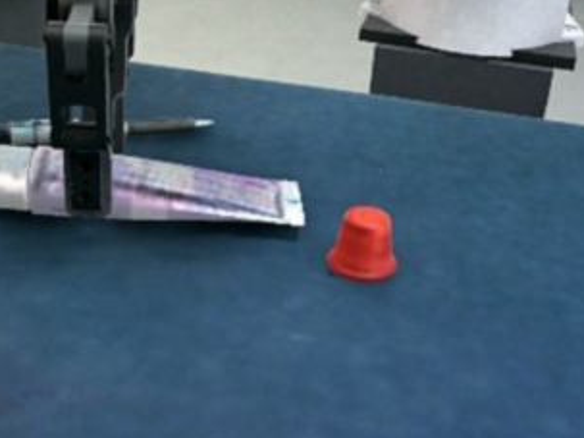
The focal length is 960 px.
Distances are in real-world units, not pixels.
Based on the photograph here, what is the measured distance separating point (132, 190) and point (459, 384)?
0.185m

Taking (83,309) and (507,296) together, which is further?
(507,296)

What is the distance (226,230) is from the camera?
1.611ft

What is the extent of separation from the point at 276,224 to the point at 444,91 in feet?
1.069

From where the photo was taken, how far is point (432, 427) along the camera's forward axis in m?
0.373

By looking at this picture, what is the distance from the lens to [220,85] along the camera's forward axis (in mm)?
668

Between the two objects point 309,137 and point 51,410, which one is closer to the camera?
point 51,410

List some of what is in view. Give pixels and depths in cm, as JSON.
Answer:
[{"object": "small red tapered cylinder", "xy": [371, 255], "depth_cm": 45.5}]

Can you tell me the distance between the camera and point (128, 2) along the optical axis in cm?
42.9

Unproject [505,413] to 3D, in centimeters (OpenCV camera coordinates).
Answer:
(8.3, 7.5, 38.4)

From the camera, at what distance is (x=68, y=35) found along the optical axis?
383 mm

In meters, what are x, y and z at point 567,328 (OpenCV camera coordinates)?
(0.123, 0.049, 0.440)

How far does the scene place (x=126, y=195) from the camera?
0.476 meters

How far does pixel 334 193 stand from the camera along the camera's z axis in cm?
53.7

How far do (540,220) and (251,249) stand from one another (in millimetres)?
163

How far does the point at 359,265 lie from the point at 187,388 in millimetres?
115

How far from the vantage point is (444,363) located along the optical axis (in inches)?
16.10

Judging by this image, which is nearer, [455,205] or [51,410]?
[51,410]
